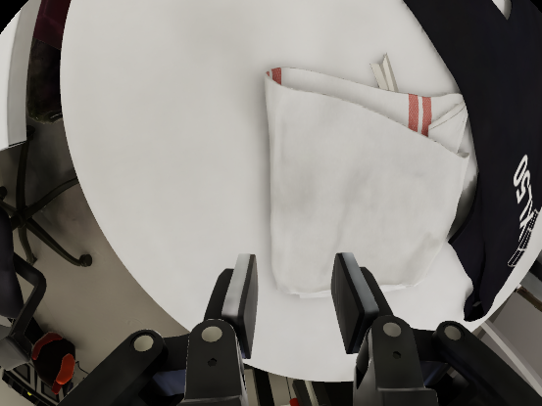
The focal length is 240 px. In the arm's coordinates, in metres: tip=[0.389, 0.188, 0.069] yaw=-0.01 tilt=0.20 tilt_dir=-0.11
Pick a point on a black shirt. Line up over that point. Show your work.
Black shirt: pixel (489, 72)
Spot straight below the gripper: (272, 217)
Error right in the image ≈ 0.201 m
Error up in the image ≈ 0.137 m
Image right, in the arm's axes = (cos(yaw), sin(yaw)) = (cos(-0.01), sin(-0.01)) = (1.000, -0.010)
Image up, in the arm's axes = (-sin(yaw), cos(yaw)) = (0.010, 1.000)
Move = error right · image right + error up · image up = 0.201 · (1.000, -0.010) + 0.137 · (0.010, 1.000) = (0.202, 0.135) m
Goal = tip + move = (0.389, 0.188) + (0.202, 0.135) = (0.591, 0.323) m
Distance to move = √(0.202² + 0.135²) = 0.243 m
Lined up to begin with (within 0.02 m)? 0.243 ≥ 0.02, so no
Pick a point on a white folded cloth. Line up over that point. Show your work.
White folded cloth: pixel (325, 144)
Spot straight below the gripper: (272, 217)
Error right in the image ≈ 0.033 m
Error up in the image ≈ 0.046 m
Image right, in the arm's axes = (cos(yaw), sin(yaw)) = (cos(-0.01), sin(-0.01)) = (1.000, -0.010)
Image up, in the arm's axes = (-sin(yaw), cos(yaw)) = (0.010, 1.000)
Move = error right · image right + error up · image up = 0.033 · (1.000, -0.010) + 0.046 · (0.010, 1.000) = (0.033, 0.046) m
Goal = tip + move = (0.389, 0.188) + (0.033, 0.046) = (0.422, 0.234) m
Distance to move = √(0.033² + 0.046²) = 0.057 m
Lined up to begin with (within 0.02 m)? 0.057 ≥ 0.02, so no
